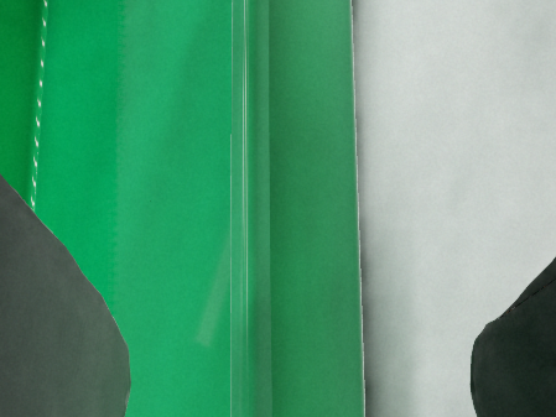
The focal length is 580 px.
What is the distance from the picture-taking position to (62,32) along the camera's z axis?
0.350 m

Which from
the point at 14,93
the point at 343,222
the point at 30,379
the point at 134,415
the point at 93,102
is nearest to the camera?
the point at 30,379

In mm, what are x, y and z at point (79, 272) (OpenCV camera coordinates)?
(-27, 9, 80)

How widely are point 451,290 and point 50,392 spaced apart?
0.130 metres

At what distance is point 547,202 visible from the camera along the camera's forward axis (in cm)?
15.9

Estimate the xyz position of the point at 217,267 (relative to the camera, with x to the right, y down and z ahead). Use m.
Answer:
(-0.025, 0.024, 0.237)

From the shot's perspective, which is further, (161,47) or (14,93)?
(14,93)

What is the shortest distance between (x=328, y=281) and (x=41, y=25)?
285 millimetres

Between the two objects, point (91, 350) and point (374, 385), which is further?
point (374, 385)

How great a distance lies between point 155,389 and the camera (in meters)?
0.253

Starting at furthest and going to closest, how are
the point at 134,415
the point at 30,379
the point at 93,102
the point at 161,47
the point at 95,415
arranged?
the point at 93,102 → the point at 161,47 → the point at 134,415 → the point at 95,415 → the point at 30,379

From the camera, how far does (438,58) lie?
0.613ft

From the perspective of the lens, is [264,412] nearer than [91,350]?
No

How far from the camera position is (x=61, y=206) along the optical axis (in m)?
0.325

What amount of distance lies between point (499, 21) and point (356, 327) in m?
0.103

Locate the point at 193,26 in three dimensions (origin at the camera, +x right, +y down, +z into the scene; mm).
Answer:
(-38, -83, 268)

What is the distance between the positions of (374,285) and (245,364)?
0.069 m

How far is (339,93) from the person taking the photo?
19.3cm

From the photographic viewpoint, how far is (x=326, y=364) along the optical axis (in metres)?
0.169

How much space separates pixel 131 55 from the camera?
0.298m

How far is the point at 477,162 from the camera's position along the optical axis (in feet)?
0.570

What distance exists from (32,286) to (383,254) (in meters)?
0.139

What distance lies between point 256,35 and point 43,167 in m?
0.234
